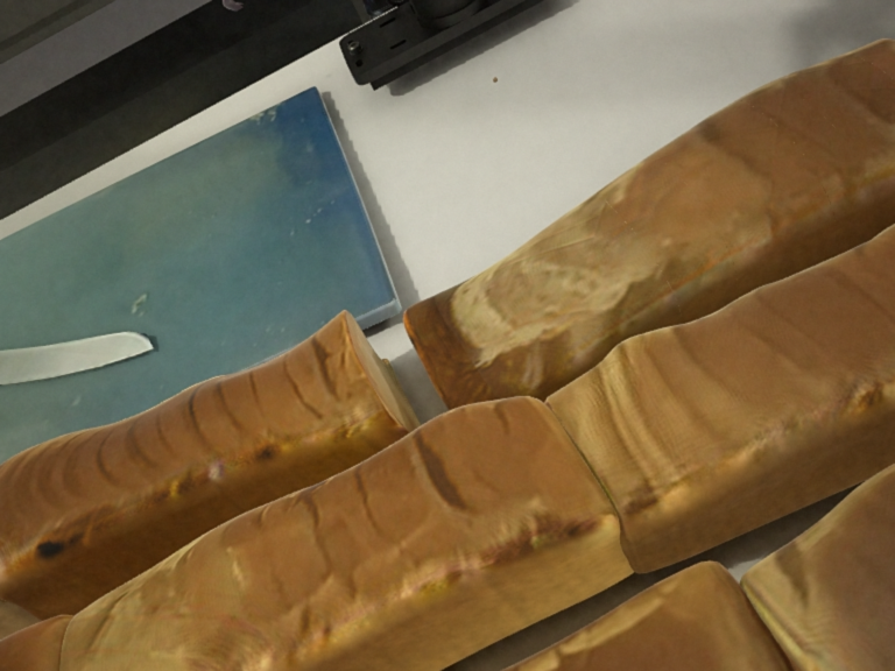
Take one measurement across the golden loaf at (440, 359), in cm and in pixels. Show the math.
True size ≈ 2.4 cm
Endpoints: (425, 369), (462, 347)
Size in pixels = √((462 - 425)² + (369 - 347)²) = 43 px
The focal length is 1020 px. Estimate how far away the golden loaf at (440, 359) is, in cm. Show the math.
Depth = focal length · true size / size in pixels = 1020 · 2.4 / 43 = 56.9 cm
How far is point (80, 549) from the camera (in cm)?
54.9
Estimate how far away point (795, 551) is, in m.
0.405
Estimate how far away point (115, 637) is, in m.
0.488
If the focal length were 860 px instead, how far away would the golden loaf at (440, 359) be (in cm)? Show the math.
Depth = focal length · true size / size in pixels = 860 · 2.4 / 43 = 48.0 cm
